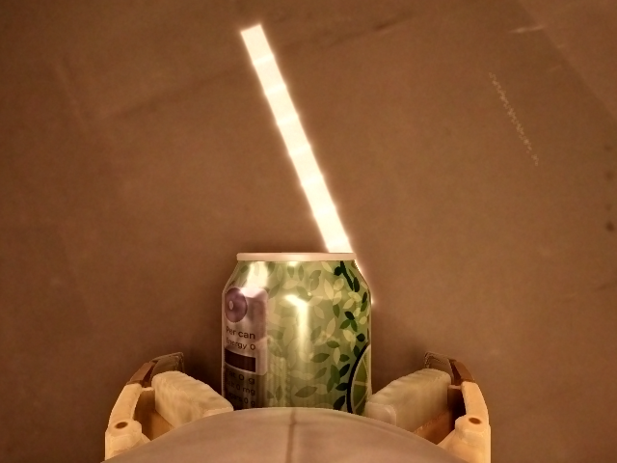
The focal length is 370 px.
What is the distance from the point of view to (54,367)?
195 millimetres

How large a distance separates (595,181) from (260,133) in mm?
186

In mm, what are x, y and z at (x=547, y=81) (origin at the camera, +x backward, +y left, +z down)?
(-206, -133, -84)

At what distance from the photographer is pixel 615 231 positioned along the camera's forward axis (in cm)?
20.2

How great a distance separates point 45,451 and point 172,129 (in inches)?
7.18

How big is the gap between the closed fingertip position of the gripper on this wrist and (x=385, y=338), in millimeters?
47

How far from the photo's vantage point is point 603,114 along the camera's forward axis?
0.672 ft

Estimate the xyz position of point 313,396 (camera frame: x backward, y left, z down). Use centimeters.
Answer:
(-13.2, -0.2, 5.9)

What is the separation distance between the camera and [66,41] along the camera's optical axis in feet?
0.669

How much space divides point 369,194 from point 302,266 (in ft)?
0.258

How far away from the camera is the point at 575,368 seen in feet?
0.649

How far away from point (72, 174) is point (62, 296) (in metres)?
0.066

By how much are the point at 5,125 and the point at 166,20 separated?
105 millimetres

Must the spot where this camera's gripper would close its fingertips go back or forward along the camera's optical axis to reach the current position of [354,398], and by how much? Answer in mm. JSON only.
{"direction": "back", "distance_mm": 42}

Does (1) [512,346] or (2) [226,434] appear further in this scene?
(1) [512,346]

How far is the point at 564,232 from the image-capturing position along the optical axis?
201mm

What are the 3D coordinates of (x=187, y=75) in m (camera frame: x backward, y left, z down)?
(-0.204, 0.067, -0.086)

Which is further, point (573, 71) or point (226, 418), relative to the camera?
point (573, 71)

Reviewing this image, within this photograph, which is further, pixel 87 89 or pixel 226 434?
pixel 87 89

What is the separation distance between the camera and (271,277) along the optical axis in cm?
13.9

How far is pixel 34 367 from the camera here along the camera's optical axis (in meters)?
0.195

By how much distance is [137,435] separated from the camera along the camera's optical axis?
0.090 m

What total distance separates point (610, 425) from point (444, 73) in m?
0.210

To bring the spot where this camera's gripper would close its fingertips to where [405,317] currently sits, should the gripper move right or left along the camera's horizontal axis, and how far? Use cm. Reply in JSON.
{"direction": "right", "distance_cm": 5.5}

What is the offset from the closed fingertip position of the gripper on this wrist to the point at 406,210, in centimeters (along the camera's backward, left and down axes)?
(-1.9, -5.6, -7.8)
